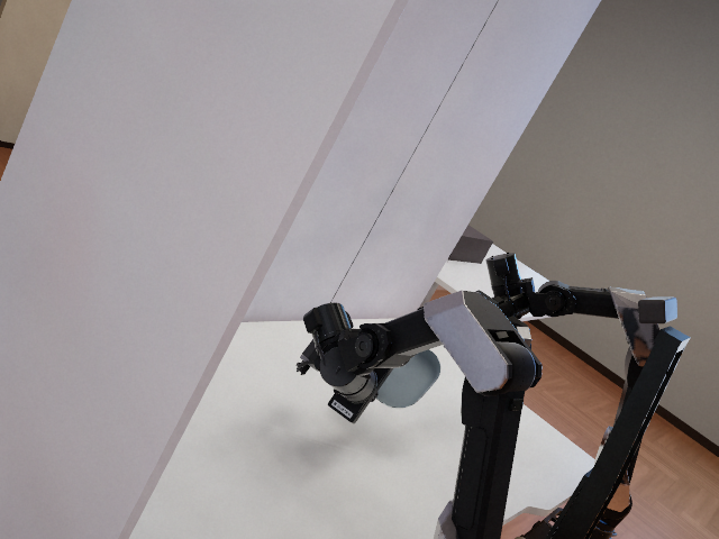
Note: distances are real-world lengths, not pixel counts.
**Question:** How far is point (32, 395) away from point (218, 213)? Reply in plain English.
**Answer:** Around 33.6cm.

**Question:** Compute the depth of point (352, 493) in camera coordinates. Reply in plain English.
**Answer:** Its depth is about 107.2cm.

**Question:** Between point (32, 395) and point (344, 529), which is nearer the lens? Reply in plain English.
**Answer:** Point (32, 395).

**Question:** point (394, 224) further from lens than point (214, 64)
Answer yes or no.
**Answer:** Yes.

